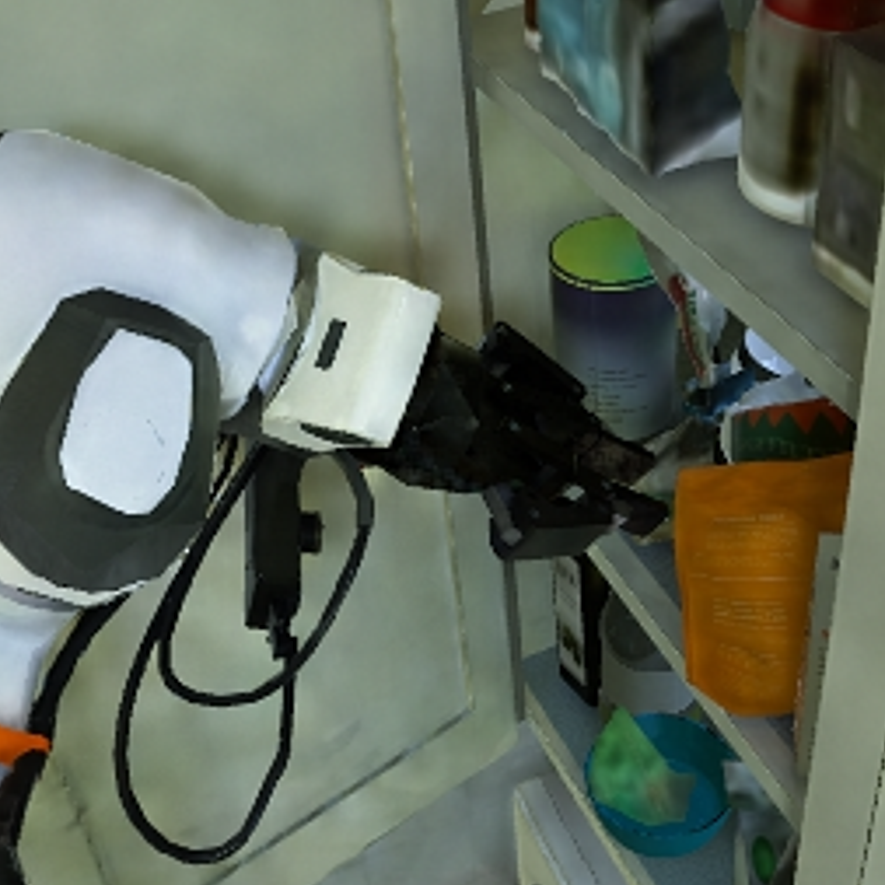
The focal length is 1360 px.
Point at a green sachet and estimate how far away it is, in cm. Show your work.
Position in the image: (620, 785)
Endpoints: (595, 746), (690, 793)
Span in the image = sqrt((690 - 595)^2 + (793 - 746)^2) = 106 px
Physical span: about 8.6 cm
Distance from the camera = focal length * physical span / span in the image = 1360 * 8.6 / 106 = 110.3 cm
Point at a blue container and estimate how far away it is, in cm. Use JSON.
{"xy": [708, 809], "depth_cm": 107.6}
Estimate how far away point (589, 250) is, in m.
0.91
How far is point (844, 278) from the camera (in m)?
0.58
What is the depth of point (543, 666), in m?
1.21
